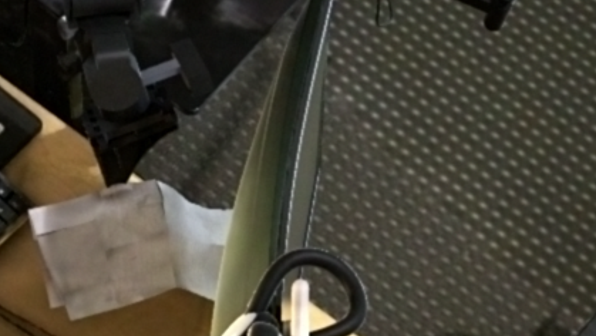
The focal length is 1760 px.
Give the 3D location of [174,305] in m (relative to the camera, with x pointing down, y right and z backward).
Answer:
(0.163, -0.147, -2.089)

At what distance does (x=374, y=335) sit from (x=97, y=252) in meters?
1.02

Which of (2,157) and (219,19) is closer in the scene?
(2,157)

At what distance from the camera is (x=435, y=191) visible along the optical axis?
10.011ft

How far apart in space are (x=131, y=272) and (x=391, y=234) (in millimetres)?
1075

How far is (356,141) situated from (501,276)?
0.34 meters

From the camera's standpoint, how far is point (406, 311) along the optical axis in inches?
116.26

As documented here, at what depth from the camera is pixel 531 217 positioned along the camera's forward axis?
10.007 feet

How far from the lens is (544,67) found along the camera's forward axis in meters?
3.18

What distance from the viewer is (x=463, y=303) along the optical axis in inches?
116.89

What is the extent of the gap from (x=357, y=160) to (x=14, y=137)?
101.3 centimetres

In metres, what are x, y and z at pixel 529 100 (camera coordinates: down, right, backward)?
(-0.121, 0.414, -3.146)

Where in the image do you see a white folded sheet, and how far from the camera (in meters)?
(124, 247), 1.996 meters

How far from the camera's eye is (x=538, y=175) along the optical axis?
121.45 inches

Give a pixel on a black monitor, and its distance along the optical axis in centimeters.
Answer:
[275,302], 159.2 centimeters

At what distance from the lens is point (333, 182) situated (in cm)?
303.8

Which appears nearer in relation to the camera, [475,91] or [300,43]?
[300,43]

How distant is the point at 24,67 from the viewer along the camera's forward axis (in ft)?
10.07

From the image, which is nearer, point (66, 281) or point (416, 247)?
point (66, 281)
